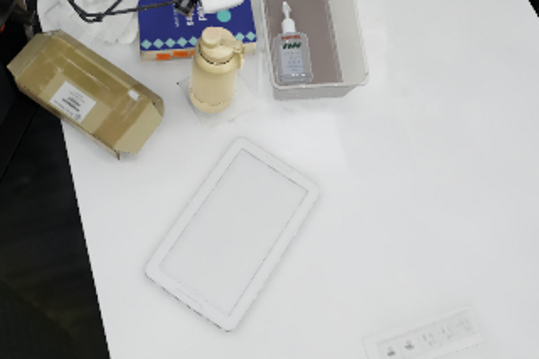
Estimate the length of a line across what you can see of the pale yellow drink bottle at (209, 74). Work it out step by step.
Physical size ≈ 8.3 cm
Edge pixels: (192, 72), (235, 79)
Size in pixels = √((235 - 192)² + (79 - 72)²) = 44 px
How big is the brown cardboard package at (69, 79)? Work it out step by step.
Physical size ≈ 31.2 cm
Edge pixels: (24, 47), (149, 135)
Size in pixels = √((149 - 24)² + (135 - 47)²) = 153 px
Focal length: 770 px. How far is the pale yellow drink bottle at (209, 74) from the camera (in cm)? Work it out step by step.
Depth = focal length · physical size / size in pixels = 770 · 8.3 / 44 = 145.3 cm
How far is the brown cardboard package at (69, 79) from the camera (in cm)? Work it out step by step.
Depth = focal length · physical size / size in pixels = 770 · 31.2 / 153 = 157.0 cm
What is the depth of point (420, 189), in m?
1.55
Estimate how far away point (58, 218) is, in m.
2.16
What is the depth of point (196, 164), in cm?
152.3
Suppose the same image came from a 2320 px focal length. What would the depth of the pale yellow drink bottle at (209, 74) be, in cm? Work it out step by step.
Depth = focal length · physical size / size in pixels = 2320 · 8.3 / 44 = 437.6 cm
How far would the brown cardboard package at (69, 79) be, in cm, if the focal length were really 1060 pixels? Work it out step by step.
Depth = focal length · physical size / size in pixels = 1060 · 31.2 / 153 = 216.2 cm
